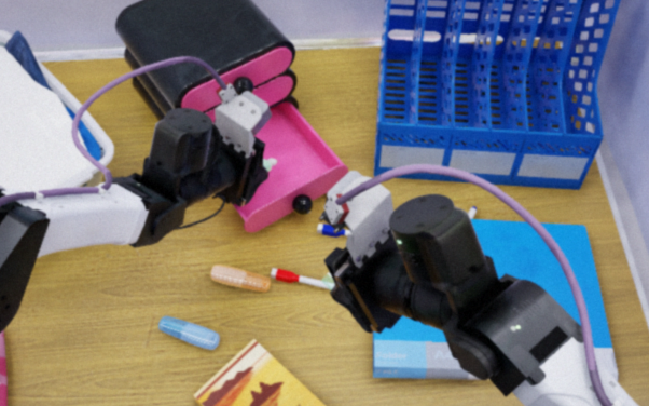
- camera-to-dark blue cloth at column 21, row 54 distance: 123 centimetres
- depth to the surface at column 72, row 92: 133 centimetres
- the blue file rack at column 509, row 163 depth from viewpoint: 117 centimetres
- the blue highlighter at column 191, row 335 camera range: 106 centimetres
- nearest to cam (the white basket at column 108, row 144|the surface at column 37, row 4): the white basket at column 108, row 144
